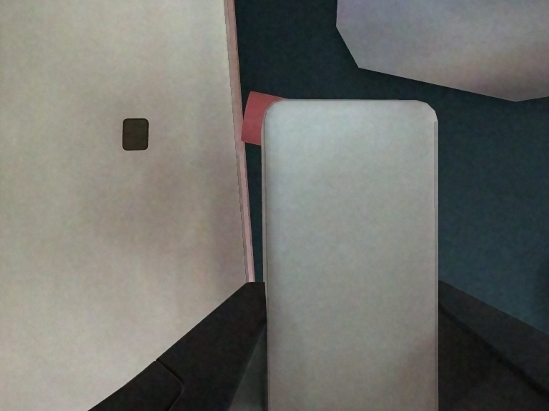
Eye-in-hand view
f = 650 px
Checking pixel (214, 306) against pixel (335, 276), the one with less depth is pixel (335, 276).
Measured from the camera, the farther of pixel (548, 404) and pixel (165, 98) is pixel (165, 98).
Seen from the camera, pixel (384, 275) lies at a depth of 8.7 centimeters.
From the lens, pixel (314, 232) is about 8.6 centimeters away.
The camera is separated from pixel (224, 73) by 14.2 centimeters.
